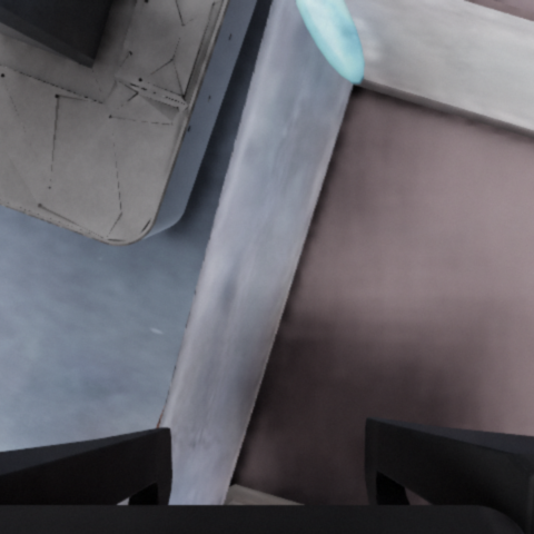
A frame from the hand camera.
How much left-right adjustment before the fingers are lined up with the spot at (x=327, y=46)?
Should be 1.6 centimeters right.
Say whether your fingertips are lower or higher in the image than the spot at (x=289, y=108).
In the image, the fingertips appear lower than the spot at (x=289, y=108).
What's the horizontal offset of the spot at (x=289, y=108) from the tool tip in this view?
0.6 centimeters right to line up with the spot at (x=289, y=108).
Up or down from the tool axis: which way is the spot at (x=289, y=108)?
In the end effector's frame, pointing straight at the spot at (x=289, y=108) requires the gripper to move up.
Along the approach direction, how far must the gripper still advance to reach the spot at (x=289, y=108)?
That'd be 4.6 centimeters.
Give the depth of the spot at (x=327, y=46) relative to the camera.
I'd say 15.7 centimeters.
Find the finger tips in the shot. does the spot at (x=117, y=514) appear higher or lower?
The spot at (x=117, y=514) is lower in the shot.
